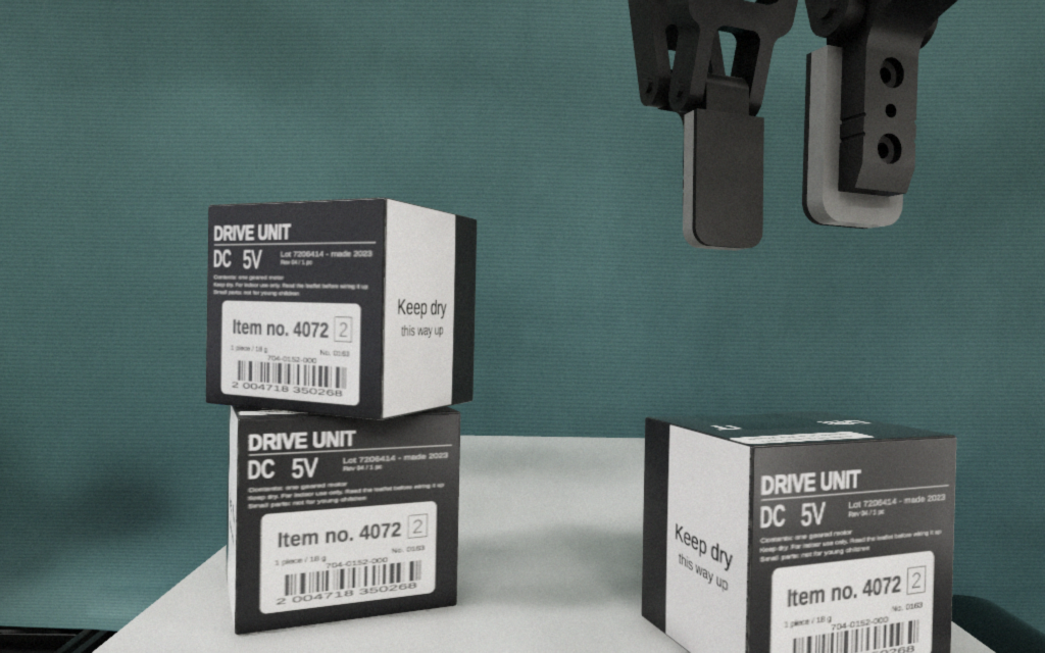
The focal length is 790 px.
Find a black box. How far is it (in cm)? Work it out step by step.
Location: (281, 290)
Edge pixels: (207, 306), (475, 310)
Span in pixels = √((475 − 207)² + (310 − 306)²) = 268 px
True span ≈ 7.3 cm
Distance = focal length × true span ÷ span in pixels = 790 × 7.3 ÷ 268 = 21.5 cm
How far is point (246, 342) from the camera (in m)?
0.208
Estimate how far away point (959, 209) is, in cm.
63.3
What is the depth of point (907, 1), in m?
0.159
